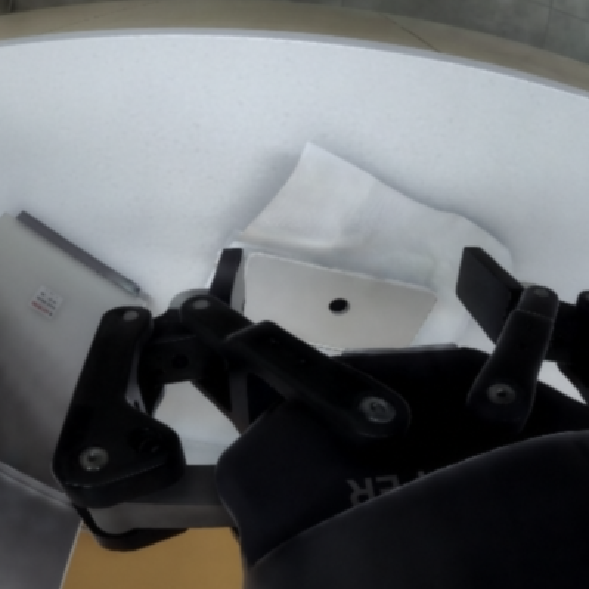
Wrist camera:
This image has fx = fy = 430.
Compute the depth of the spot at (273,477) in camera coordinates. 6.6 cm.
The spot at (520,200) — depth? 33.9 cm.
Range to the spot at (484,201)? 34.3 cm.
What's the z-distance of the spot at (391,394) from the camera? 7.6 cm.
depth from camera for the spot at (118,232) 38.9 cm.
